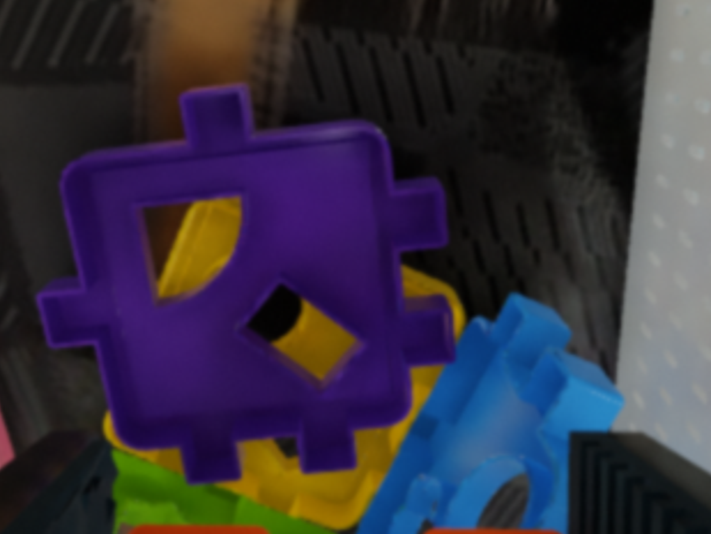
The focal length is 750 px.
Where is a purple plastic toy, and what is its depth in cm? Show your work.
Position in the image: (150, 362)
Edges: (36, 297), (402, 270)
Span in pixels = √((402 - 36)² + (297 - 270)²) = 367 px
Physical span ≈ 11.0 cm
Depth = focal length × physical span / span in pixels = 750 × 11.0 / 367 = 22.5 cm
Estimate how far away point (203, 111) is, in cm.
21.8
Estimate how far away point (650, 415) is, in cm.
22.7
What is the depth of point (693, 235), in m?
0.20
